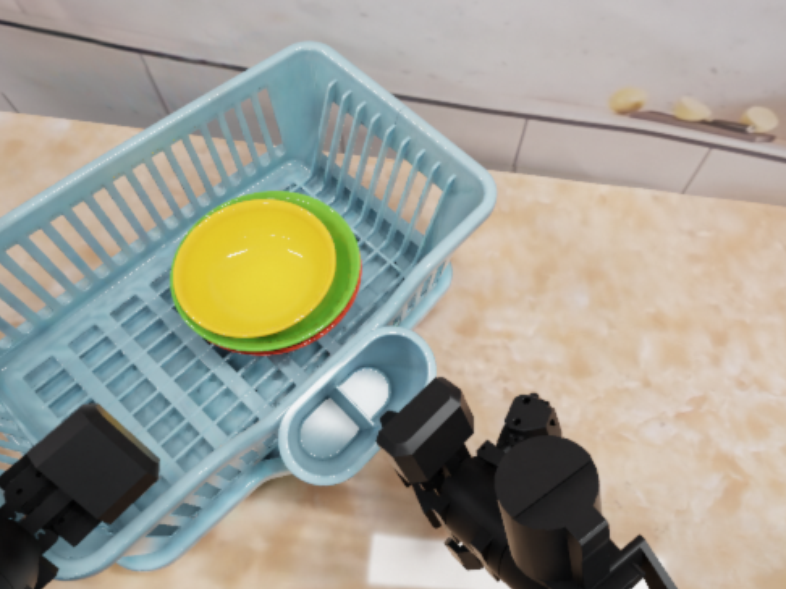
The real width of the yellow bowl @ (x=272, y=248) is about 5.7 in.
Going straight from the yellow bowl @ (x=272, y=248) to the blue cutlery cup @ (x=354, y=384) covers 6.4 in.
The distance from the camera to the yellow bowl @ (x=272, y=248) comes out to 24.9 in.
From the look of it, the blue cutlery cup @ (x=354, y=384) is 23.8 in from the camera.
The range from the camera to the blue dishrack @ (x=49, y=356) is 23.1 in.
